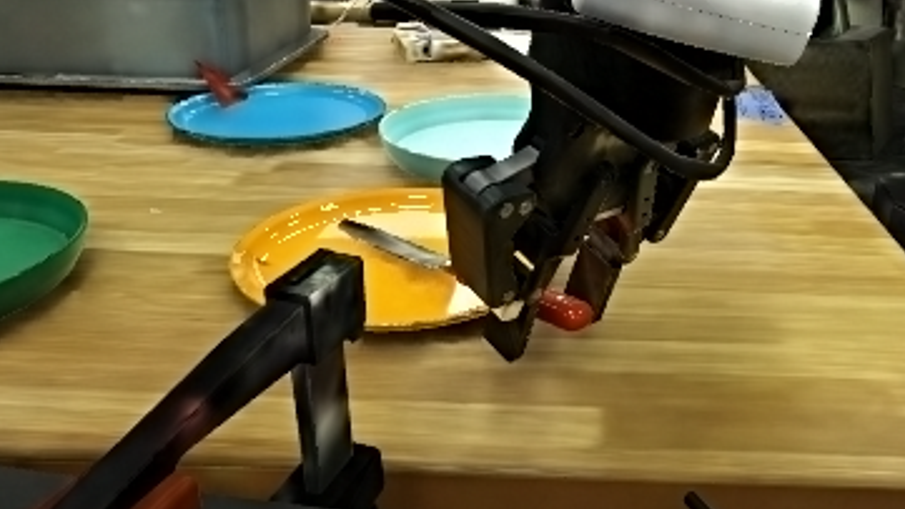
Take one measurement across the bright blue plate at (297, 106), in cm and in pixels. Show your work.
Physical size ≈ 17.7 cm
Opposite edges: (165, 114), (383, 114)
Size in the image = 383 − 165 = 218 px
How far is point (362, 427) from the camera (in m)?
0.327
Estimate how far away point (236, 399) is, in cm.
18.3
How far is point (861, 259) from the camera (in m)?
0.491
